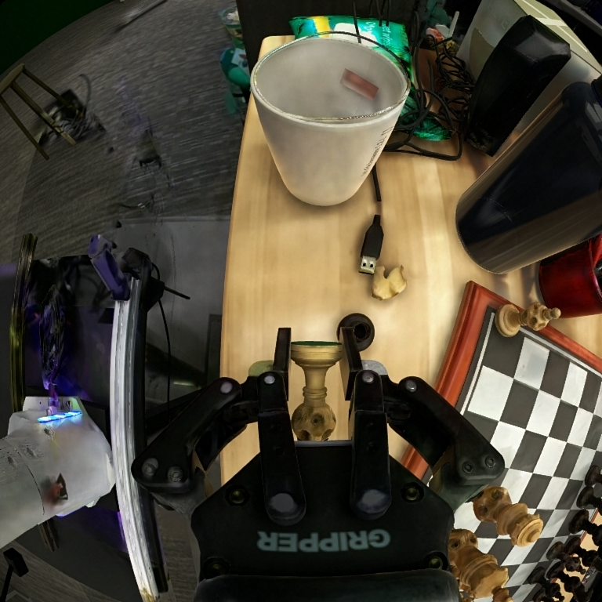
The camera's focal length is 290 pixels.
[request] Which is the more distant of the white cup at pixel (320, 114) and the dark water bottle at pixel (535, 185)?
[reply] white cup
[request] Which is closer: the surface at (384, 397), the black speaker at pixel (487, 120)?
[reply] surface at (384, 397)
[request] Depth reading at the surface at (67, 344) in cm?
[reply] 35.8
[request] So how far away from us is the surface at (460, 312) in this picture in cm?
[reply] 22.7
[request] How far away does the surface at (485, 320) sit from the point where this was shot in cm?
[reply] 21.4
